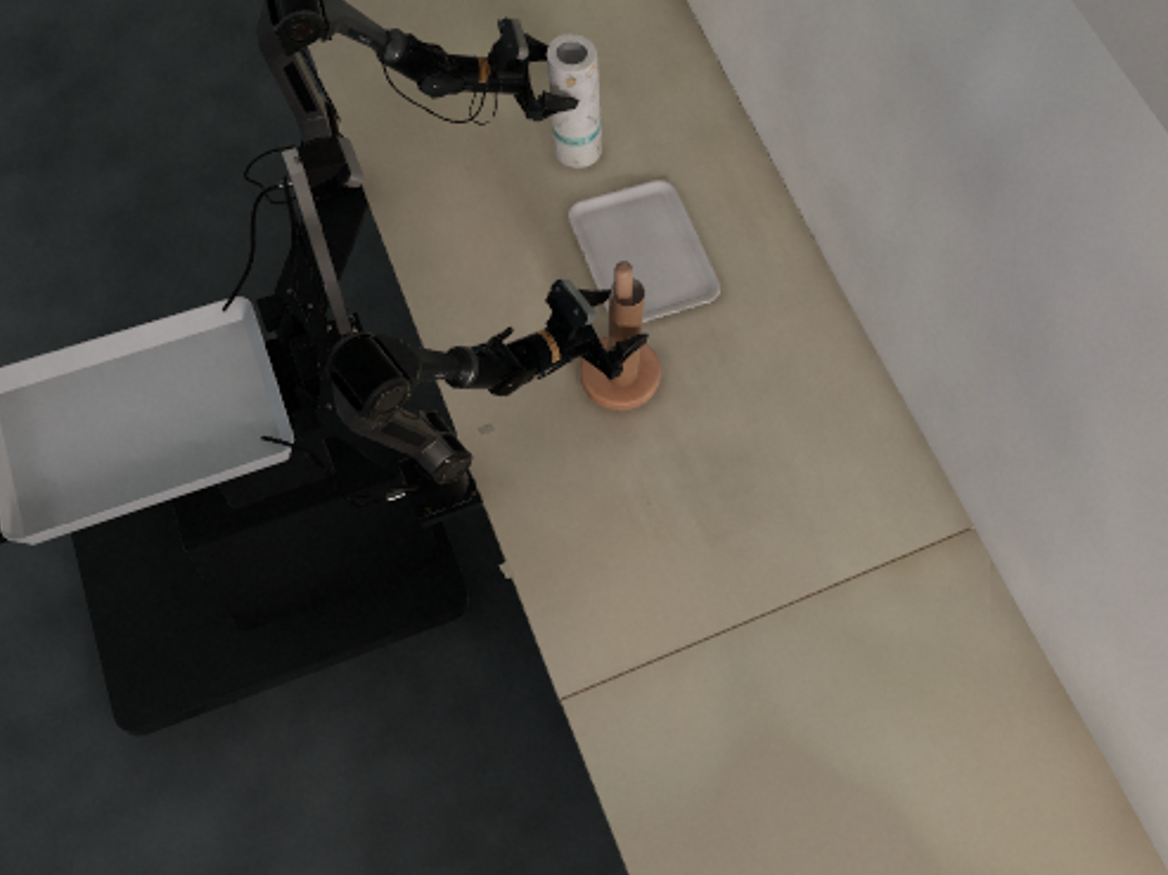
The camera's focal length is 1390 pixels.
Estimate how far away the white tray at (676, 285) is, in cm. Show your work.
Physical size: about 19.7 cm
Opposite edges: (592, 273), (696, 230)
Size in pixels = sqrt((696 - 592)^2 + (273 - 230)^2) = 113 px
Depth = focal length * physical size / size in pixels = 1390 * 19.7 / 113 = 242.3 cm
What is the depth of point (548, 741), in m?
2.70
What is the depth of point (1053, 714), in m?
2.02
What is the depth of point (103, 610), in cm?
269.6
